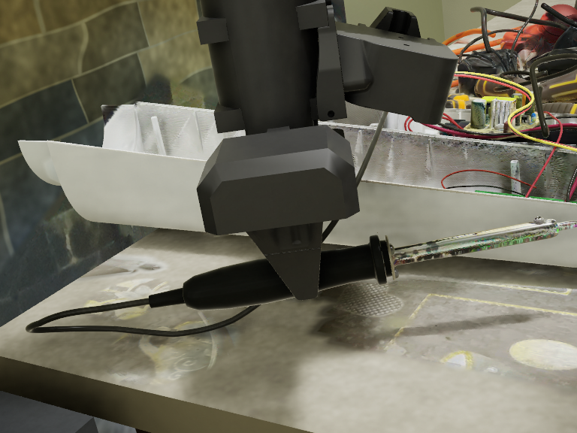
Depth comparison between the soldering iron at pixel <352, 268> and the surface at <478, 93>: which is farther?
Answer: surface at <478, 93>
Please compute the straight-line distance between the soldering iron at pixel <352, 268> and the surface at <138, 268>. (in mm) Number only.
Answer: 218
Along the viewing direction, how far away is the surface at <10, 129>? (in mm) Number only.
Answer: 1253
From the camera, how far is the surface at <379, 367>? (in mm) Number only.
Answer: 400
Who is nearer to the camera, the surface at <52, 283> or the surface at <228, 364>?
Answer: surface at <228, 364>
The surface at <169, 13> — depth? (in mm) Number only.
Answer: 1563
